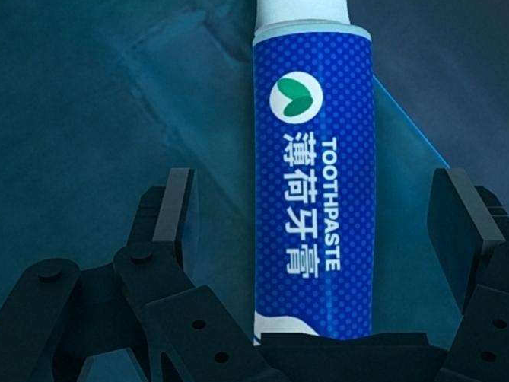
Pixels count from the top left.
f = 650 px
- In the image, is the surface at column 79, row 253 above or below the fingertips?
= below
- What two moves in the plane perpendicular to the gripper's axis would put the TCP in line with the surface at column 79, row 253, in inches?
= 3.0 left and 1.3 down
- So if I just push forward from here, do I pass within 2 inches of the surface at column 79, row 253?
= no
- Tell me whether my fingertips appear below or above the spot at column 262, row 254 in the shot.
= above
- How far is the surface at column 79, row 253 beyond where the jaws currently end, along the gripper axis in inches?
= 0.8
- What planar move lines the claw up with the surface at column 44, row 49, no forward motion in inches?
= 3.5 left and 0.9 up
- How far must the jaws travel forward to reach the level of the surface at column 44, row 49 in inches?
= 2.4
